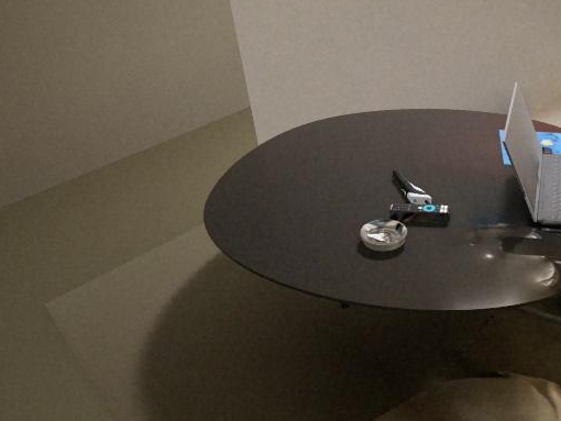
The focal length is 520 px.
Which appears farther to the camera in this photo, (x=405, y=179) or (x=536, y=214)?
(x=405, y=179)

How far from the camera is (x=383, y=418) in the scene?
117.8cm

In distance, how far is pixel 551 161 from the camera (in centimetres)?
132.6

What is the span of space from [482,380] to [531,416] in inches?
5.84

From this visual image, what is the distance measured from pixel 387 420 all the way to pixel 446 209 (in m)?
0.498

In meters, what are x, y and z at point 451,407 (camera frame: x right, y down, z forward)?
(0.381, 0.437, 1.144)

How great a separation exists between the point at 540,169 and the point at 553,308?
0.378m

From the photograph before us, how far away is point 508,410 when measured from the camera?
3.589ft

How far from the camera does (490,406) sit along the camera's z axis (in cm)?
111.8

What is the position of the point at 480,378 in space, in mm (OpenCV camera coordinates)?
(472, 397, 1214)

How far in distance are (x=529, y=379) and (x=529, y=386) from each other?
0.116ft

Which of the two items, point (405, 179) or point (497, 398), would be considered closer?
point (497, 398)

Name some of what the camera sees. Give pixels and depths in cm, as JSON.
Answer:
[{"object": "black remote control", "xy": [436, 211], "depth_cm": 119.7}, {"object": "glass ashtray", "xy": [385, 236], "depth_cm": 117.8}]

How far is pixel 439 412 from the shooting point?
113.9 centimetres

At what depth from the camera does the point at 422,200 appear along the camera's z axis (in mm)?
1266

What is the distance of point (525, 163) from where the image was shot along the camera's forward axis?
1.174 m

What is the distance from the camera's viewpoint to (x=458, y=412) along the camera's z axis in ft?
3.697

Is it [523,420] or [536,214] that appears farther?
[536,214]
